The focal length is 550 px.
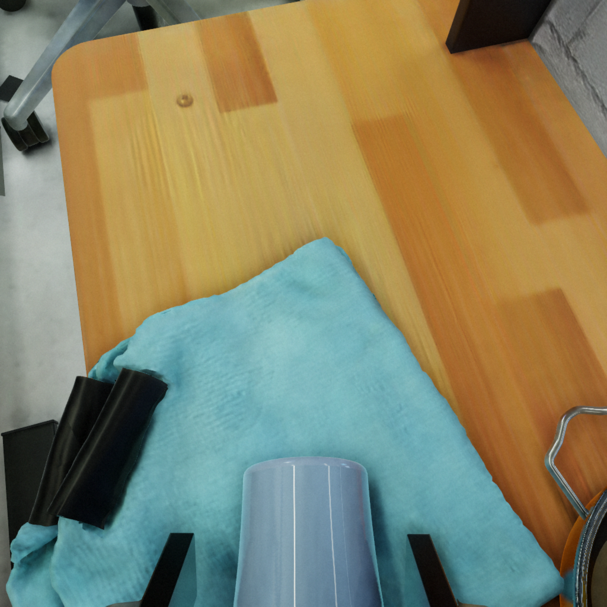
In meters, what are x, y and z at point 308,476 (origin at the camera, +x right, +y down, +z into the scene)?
(0.001, 0.048, 0.154)

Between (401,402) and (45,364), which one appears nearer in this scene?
(401,402)

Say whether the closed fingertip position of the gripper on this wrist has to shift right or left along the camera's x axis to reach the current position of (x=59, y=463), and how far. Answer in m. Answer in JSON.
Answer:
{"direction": "left", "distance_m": 0.080}

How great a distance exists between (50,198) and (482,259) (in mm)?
872

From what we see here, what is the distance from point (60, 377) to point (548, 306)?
0.744 m

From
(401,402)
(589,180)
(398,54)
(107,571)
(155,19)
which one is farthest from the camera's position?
(155,19)

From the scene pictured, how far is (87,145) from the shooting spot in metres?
0.260

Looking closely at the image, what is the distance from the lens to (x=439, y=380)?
215 mm

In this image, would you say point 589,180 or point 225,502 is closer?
point 225,502

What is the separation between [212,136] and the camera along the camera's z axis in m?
0.262

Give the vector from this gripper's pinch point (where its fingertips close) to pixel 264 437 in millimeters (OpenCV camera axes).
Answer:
(-13, -29, 22)

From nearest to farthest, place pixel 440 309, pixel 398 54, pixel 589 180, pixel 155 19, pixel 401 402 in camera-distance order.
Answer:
pixel 401 402, pixel 440 309, pixel 589 180, pixel 398 54, pixel 155 19

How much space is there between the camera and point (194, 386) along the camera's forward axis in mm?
197

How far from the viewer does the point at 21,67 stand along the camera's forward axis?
1049 mm

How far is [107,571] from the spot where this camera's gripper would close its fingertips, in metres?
0.062

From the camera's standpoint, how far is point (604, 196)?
0.817ft

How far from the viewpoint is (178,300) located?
229mm

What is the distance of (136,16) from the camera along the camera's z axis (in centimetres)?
101.7

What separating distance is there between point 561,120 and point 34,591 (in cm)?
29.1

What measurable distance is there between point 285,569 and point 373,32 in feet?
0.854

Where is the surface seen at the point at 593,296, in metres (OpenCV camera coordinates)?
(0.121, -0.003, 0.229)

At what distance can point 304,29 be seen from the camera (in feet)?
0.953

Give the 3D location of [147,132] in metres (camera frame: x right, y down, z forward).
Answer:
(-0.075, -0.082, 0.263)

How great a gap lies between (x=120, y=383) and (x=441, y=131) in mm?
186

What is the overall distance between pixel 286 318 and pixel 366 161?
93 millimetres

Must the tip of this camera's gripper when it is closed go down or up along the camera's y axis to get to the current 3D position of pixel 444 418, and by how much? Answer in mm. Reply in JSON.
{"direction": "up", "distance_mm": 34}

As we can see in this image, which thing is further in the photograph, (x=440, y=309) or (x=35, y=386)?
(x=35, y=386)
